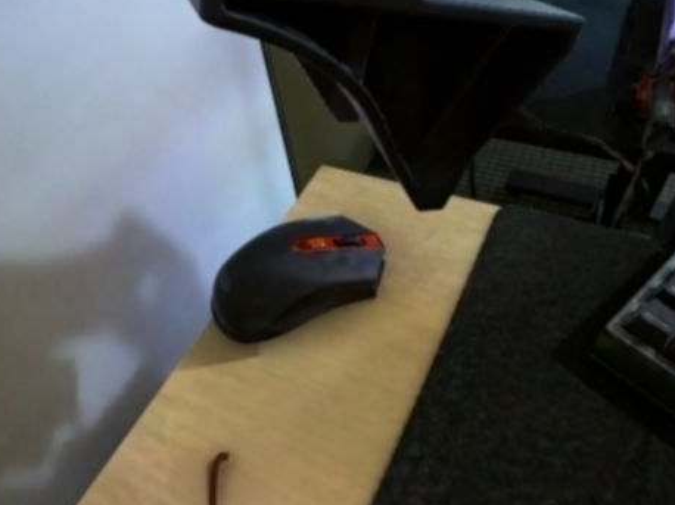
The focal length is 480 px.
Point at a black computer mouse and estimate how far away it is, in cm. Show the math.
Position in the image: (341, 255)
Edge pixels: (210, 308), (380, 239)
Size in pixels = sqrt((380 - 210)**2 + (308 - 239)**2) = 183 px
True size ~ 11.5 cm
Depth = focal length * true size / size in pixels = 480 * 11.5 / 183 = 30.2 cm
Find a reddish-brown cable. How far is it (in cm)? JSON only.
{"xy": [223, 455], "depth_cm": 23.8}
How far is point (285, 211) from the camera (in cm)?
107.1
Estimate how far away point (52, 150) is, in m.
0.537
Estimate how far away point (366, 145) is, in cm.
143.2
